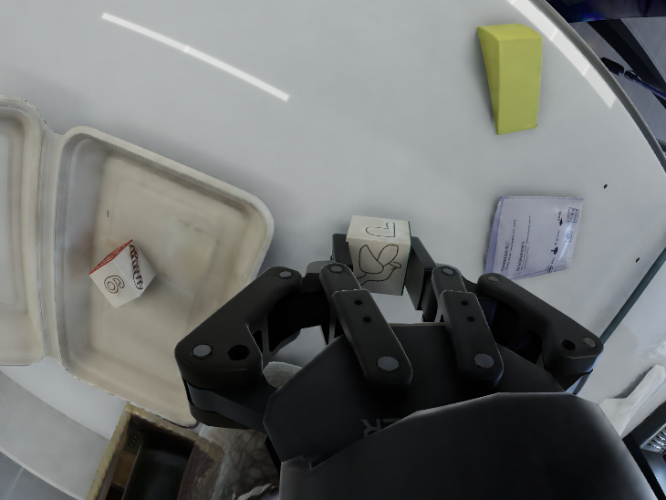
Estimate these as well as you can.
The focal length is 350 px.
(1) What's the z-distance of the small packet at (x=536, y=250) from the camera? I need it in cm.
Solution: 21.7 cm from the camera.
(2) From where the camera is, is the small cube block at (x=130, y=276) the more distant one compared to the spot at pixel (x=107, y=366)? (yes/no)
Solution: no
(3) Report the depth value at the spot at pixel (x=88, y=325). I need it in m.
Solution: Maybe 0.249 m.
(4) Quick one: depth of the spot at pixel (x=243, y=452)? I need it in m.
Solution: I'd say 0.172 m.
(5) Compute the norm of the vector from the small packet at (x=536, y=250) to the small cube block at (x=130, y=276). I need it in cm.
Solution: Best guess: 27.7 cm.
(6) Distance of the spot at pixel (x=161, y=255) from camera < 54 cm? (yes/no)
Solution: yes
